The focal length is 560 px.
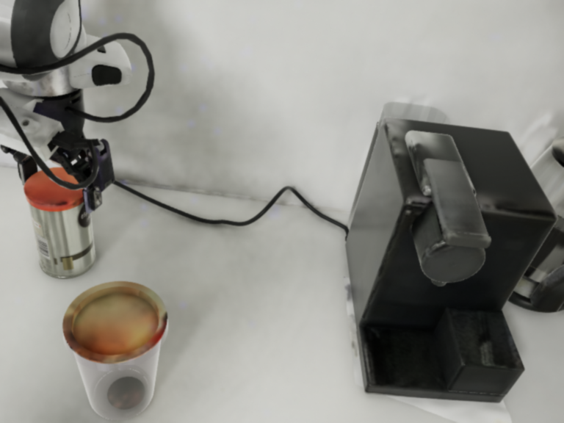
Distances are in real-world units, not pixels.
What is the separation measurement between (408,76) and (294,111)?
0.171 m

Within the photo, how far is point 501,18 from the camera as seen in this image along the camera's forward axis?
728mm

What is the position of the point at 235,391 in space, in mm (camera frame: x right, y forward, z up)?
(-56, 667, -215)

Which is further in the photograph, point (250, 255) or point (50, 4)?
point (250, 255)

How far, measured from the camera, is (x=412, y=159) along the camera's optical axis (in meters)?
0.654

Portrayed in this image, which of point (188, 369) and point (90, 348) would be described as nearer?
point (90, 348)

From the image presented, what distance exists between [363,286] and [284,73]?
315 mm

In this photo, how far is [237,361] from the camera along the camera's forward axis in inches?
27.52

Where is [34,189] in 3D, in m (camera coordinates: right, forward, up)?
(-0.304, 0.686, 0.027)

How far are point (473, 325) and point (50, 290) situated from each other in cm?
54.7

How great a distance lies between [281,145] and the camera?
2.852 feet

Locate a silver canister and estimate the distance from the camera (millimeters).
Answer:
(70, 247), 725 millimeters

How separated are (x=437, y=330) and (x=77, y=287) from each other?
481 millimetres

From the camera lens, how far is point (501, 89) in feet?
2.603

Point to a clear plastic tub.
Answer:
(126, 391)

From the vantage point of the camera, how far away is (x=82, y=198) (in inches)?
27.22

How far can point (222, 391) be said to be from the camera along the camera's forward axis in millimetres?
666

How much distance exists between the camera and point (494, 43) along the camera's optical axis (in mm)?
751

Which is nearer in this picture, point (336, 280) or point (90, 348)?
point (90, 348)

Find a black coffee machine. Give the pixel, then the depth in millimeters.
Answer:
(444, 288), 690 millimeters
